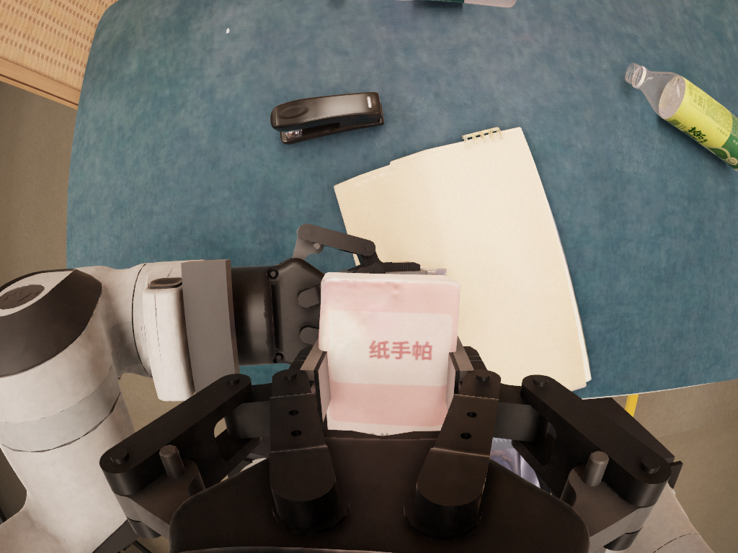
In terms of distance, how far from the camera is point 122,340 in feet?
0.635

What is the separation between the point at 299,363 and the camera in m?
0.134

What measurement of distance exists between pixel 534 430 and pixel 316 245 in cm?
19.7

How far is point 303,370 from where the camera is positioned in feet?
0.394

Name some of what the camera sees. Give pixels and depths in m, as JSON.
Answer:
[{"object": "black stapler", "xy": [359, 114], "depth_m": 0.335}, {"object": "bottle", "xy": [678, 94], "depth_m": 0.254}]

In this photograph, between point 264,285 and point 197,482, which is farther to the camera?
point 264,285

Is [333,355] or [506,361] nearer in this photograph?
[333,355]

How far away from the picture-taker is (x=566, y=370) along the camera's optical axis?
349 millimetres

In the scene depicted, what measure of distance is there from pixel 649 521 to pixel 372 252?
1.462ft

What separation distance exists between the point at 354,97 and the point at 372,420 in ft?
1.011

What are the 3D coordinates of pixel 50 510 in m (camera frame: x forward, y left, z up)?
(0.117, 0.186, -0.136)

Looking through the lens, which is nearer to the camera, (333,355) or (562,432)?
(562,432)

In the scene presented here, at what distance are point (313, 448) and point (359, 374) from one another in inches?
2.82

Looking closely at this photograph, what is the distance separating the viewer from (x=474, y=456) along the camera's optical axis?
62 mm

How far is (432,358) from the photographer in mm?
133

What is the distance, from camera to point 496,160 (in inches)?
13.70

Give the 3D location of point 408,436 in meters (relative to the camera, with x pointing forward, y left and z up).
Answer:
(0.083, -0.010, -0.040)

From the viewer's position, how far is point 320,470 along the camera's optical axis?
0.059 m
